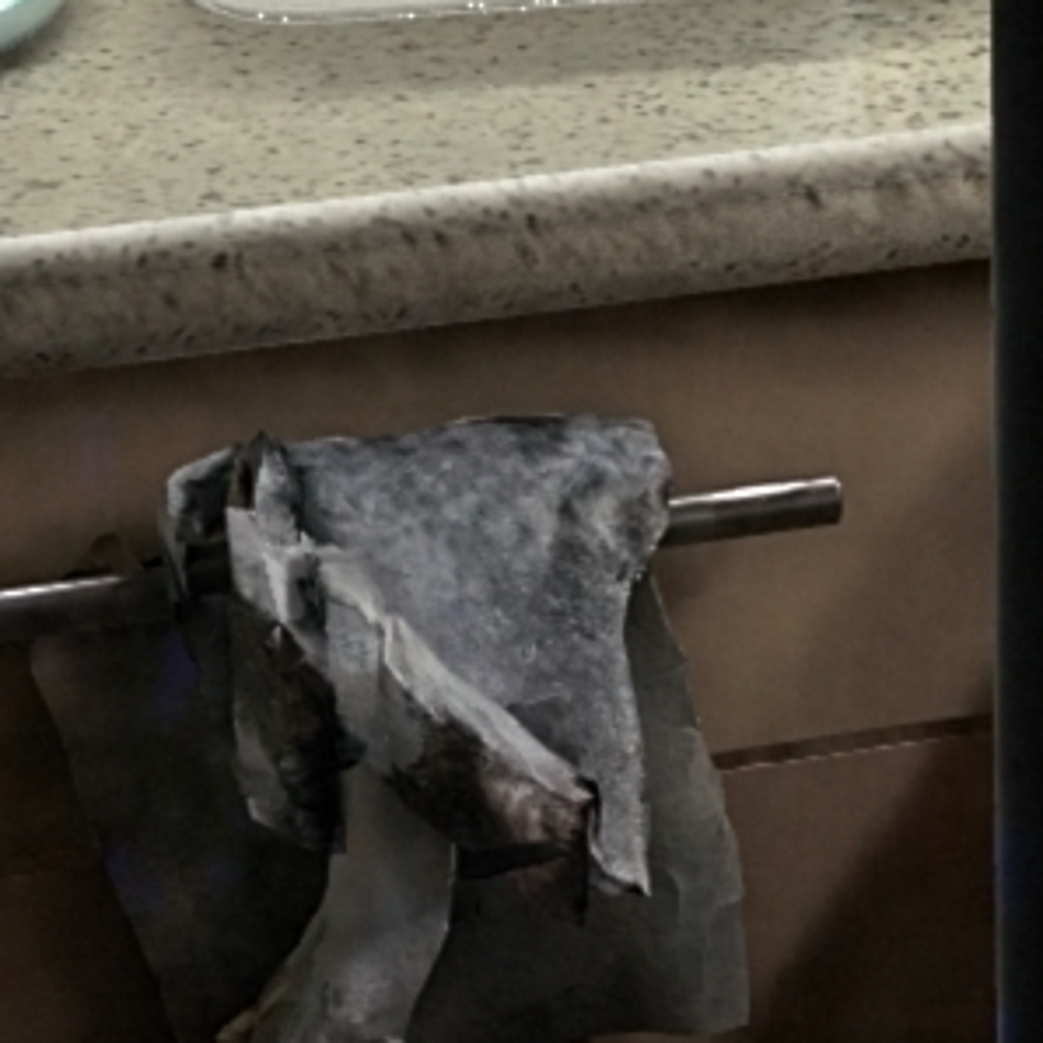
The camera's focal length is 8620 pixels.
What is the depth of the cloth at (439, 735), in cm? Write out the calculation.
Physical size ≈ 14.9 cm
Opposite edges: (70, 763), (696, 717)
Size in pixels = sqrt((696 - 70)^2 + (763 - 717)^2) = 628 px
Distance = focal length * physical size / size in pixels = 8620 * 14.9 / 628 = 204.5 cm
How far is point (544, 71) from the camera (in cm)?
207.9
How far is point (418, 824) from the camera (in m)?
1.989
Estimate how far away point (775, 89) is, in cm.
206.6
